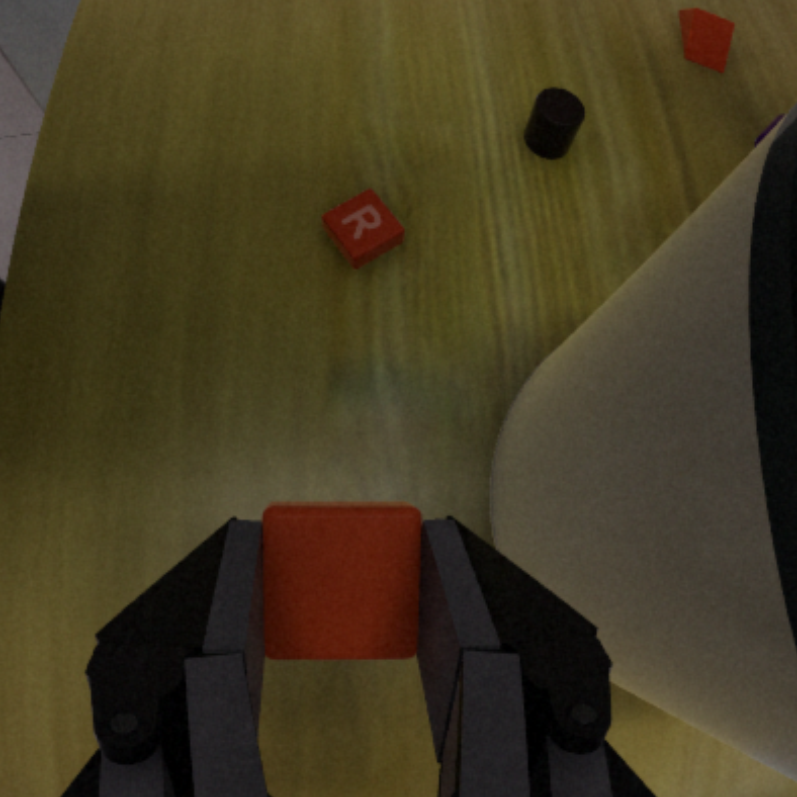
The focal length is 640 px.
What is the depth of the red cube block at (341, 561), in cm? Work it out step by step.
True size ≈ 3.1 cm
Edges: (341, 502), (341, 659)
Size in the image = 659 - 502 = 157 px
Distance from the camera = focal length * true size / size in the image = 640 * 3.1 / 157 = 12.6 cm
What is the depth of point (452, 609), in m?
0.09
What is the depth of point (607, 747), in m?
0.07
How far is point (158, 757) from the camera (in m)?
0.07
